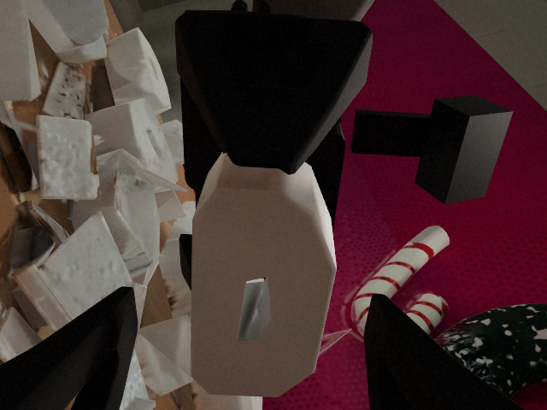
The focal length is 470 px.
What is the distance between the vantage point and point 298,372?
131mm

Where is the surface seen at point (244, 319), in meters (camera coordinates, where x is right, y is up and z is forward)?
(-0.008, -0.032, 0.131)

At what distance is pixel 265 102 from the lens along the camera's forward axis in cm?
20.0

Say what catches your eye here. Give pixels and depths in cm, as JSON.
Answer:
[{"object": "styrofoam offcut", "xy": [67, 144], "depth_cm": 27.1}]

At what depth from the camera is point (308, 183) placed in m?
0.11

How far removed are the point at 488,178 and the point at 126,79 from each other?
10.67 inches

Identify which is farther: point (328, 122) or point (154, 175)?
point (154, 175)

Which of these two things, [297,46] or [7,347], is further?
[7,347]

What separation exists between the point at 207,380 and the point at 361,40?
0.12 m

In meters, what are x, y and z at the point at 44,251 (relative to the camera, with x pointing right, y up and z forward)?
(-0.122, -0.025, 0.249)

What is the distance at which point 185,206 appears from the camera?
40.7 centimetres

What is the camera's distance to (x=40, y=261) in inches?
9.62

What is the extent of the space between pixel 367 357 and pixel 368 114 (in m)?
0.13

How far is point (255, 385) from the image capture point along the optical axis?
0.13 meters

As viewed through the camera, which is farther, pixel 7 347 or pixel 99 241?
pixel 99 241

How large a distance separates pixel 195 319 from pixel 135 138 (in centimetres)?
21.9

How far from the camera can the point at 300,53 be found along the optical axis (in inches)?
6.14

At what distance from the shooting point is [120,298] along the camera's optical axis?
0.341 feet
